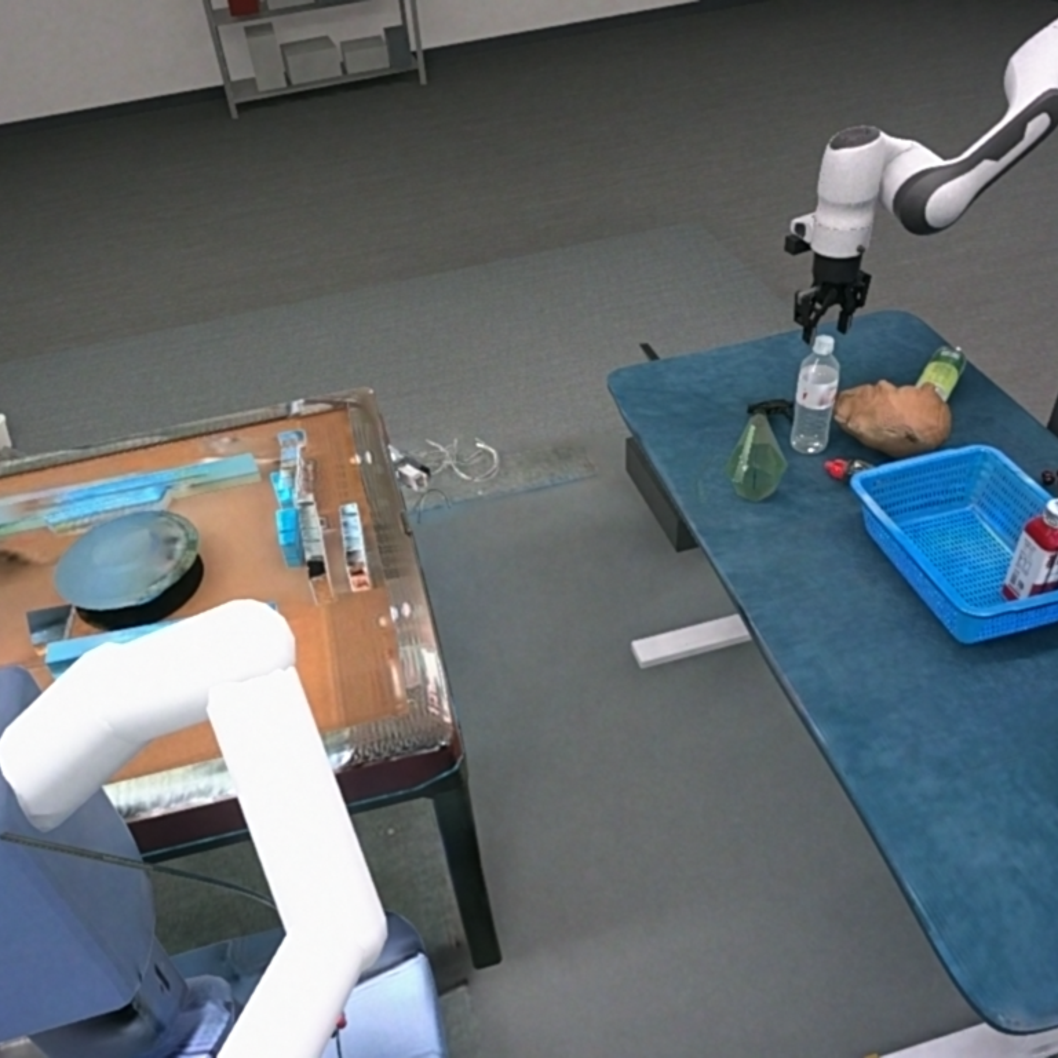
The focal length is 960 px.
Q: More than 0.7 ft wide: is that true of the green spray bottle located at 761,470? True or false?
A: false
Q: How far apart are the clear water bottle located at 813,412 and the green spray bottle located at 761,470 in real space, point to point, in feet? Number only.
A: 0.6
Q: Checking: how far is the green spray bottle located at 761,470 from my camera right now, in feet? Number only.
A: 5.4
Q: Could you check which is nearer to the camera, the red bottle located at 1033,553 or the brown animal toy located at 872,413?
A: red bottle
